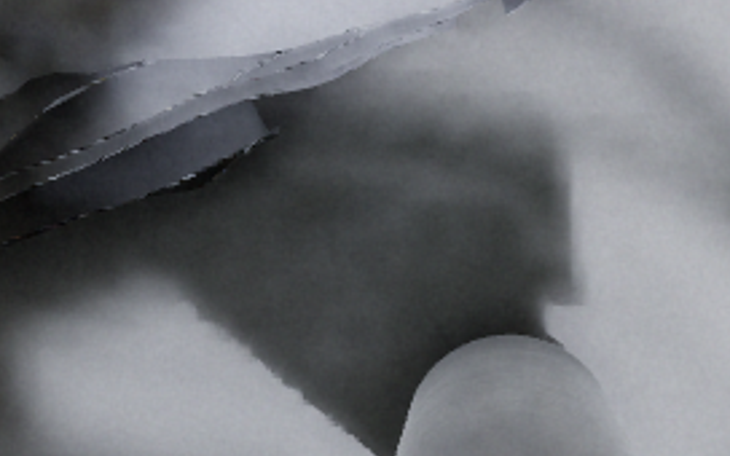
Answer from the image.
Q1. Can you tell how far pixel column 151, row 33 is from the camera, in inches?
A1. Maybe 5.5in.

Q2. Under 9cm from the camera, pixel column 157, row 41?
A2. Nope

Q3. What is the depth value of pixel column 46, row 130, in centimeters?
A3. About 15.2cm from the camera.

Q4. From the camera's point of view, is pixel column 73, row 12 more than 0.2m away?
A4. Nope

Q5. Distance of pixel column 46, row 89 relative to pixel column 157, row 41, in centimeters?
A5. Around 1.7cm, point to point.

